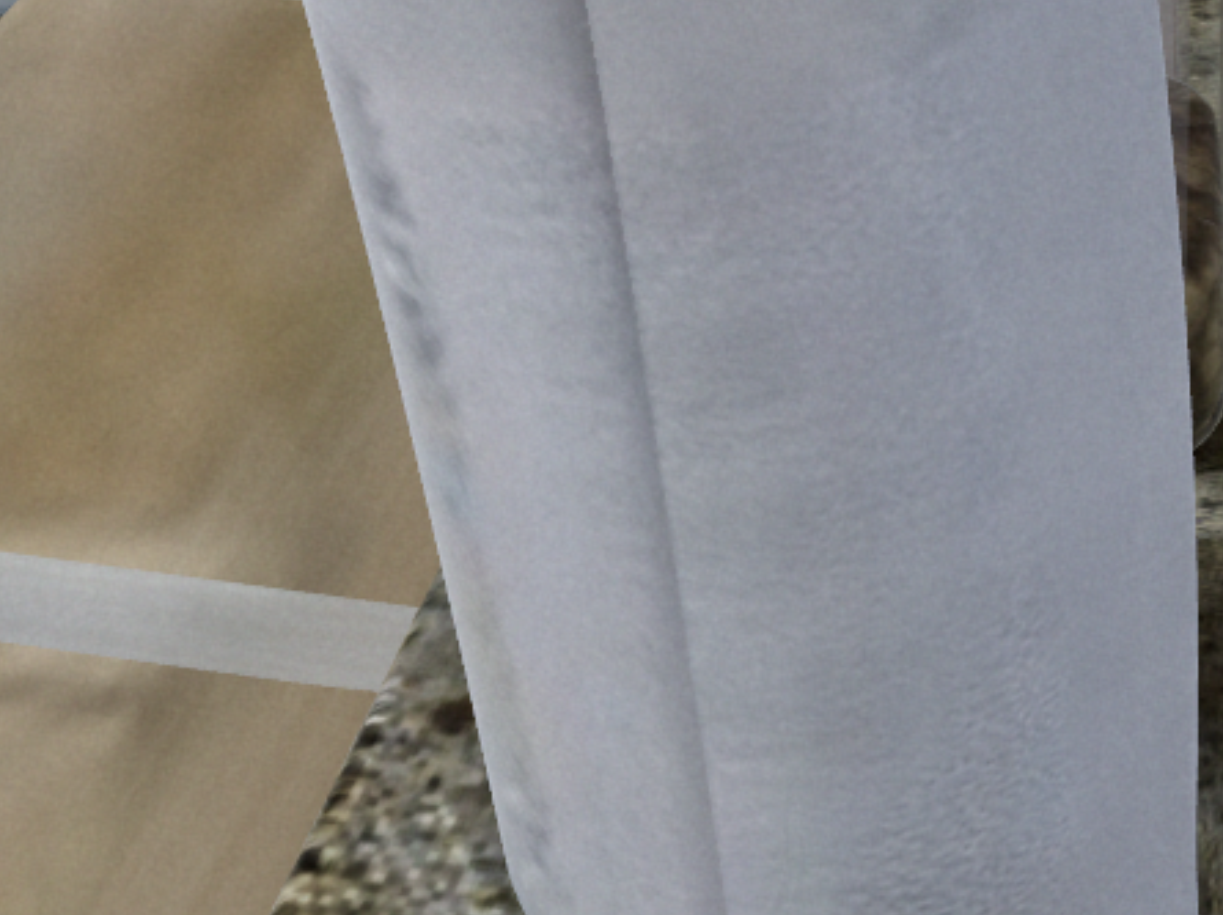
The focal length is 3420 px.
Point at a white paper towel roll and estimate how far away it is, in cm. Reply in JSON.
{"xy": [897, 287], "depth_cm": 57.1}
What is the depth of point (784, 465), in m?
0.58
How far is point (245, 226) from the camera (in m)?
1.08
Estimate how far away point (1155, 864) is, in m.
0.68
